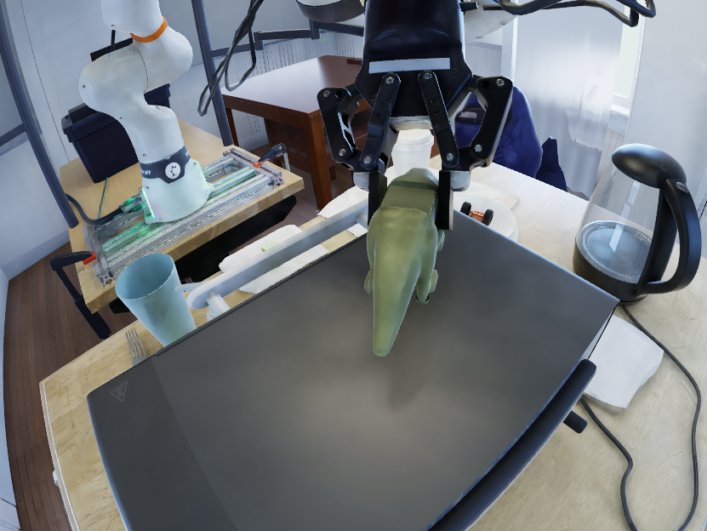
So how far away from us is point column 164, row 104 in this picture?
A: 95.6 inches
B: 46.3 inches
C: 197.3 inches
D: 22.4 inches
B: 46.3 inches

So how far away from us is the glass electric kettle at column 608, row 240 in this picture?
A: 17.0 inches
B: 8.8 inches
A: 17.0 inches

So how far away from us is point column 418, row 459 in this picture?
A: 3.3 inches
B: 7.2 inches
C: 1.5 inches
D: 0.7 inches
B: 7.2 inches

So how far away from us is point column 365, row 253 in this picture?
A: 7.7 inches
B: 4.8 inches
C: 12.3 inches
C: 12.3 inches

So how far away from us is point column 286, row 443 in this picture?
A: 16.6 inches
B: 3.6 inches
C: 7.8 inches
C: 7.8 inches

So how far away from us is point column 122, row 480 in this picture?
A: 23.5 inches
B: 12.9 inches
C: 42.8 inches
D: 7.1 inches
D: 7.1 inches

